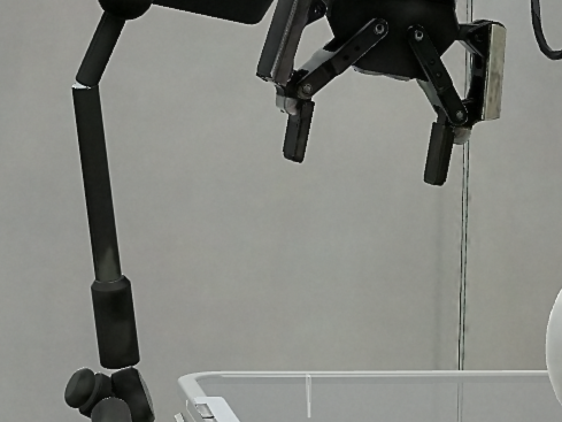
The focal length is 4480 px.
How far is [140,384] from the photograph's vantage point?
264.9 centimetres

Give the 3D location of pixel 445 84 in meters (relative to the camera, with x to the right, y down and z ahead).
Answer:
(0.100, -0.077, 2.728)

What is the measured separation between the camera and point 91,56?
2608 millimetres

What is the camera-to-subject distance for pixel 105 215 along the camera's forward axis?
263.5 centimetres

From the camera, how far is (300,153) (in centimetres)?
271.1

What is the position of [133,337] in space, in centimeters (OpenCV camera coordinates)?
(-8.7, 7.5, 266.1)

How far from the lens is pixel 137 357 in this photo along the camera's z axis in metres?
2.666

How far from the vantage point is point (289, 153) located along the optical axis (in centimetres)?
271.9

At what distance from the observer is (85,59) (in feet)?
8.566

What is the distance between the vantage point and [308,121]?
2710 mm

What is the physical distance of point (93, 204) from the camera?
263.3cm
